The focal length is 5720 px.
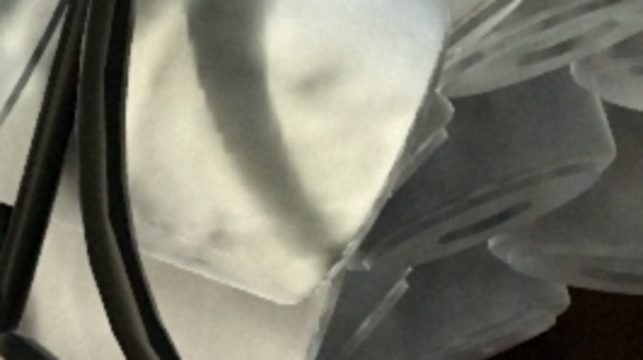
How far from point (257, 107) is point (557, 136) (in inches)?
5.61

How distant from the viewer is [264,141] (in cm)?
54.3

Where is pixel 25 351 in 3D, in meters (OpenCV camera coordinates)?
(-0.028, 0.016, 0.537)

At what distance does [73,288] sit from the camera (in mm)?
599

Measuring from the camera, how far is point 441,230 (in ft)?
2.250

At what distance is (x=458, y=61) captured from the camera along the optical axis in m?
0.624

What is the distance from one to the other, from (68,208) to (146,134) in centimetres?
1.4

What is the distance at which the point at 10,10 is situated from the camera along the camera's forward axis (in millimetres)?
534

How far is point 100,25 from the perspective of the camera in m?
0.523

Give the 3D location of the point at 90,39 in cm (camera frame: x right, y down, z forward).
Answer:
(-2.1, -1.3, 52.3)

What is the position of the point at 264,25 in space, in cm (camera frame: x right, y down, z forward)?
(-0.5, -1.5, 54.2)

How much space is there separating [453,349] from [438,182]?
0.066m

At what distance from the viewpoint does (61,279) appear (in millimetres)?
598

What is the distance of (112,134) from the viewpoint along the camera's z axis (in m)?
0.519

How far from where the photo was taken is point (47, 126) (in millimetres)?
536
